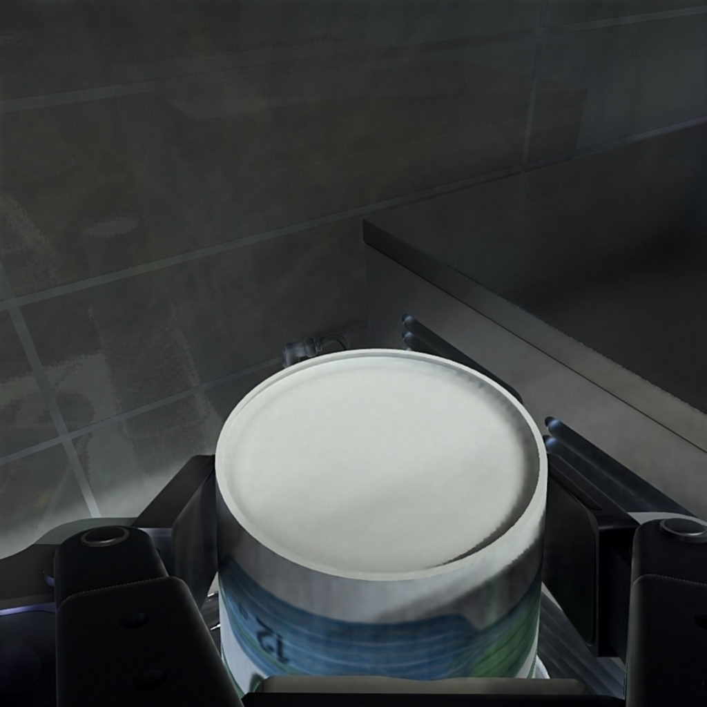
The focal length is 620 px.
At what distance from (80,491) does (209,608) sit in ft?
0.546

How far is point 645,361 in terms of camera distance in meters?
0.238

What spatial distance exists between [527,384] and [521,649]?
19.3 cm

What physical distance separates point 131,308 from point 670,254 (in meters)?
0.313

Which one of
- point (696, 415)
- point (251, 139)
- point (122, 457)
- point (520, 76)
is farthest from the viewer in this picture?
point (520, 76)

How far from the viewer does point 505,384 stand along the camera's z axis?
1.014 ft

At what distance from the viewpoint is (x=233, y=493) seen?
0.332 feet

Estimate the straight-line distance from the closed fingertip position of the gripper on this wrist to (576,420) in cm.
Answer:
16.7

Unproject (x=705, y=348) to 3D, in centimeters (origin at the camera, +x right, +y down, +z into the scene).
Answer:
(14.0, -0.2, 24.4)

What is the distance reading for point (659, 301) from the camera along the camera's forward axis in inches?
10.82

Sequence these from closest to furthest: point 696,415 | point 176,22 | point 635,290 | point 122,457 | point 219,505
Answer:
point 219,505 < point 696,415 < point 635,290 < point 176,22 < point 122,457

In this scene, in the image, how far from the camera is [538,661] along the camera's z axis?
9.91 inches

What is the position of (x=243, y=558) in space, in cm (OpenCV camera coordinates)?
(-1.7, 3.2, 9.5)

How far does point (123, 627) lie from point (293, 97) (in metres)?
0.377

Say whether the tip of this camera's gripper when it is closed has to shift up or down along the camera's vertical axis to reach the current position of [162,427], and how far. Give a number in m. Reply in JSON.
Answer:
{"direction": "down", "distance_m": 0.024}

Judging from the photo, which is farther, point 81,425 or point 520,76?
point 520,76

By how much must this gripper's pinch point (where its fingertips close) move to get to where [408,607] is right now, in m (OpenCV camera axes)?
(0.003, 0.006, -0.043)

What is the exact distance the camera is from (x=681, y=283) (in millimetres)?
288

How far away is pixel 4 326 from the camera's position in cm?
35.4

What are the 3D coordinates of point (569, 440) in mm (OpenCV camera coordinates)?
(98, 40, 280)

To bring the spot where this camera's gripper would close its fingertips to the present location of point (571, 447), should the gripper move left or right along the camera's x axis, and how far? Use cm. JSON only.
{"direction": "right", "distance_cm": 9.4}

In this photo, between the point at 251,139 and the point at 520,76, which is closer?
the point at 251,139

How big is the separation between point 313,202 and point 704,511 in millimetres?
301

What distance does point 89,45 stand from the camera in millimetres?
311

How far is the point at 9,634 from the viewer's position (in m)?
0.071

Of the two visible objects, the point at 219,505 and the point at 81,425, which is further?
the point at 81,425

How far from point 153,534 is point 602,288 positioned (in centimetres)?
25.2
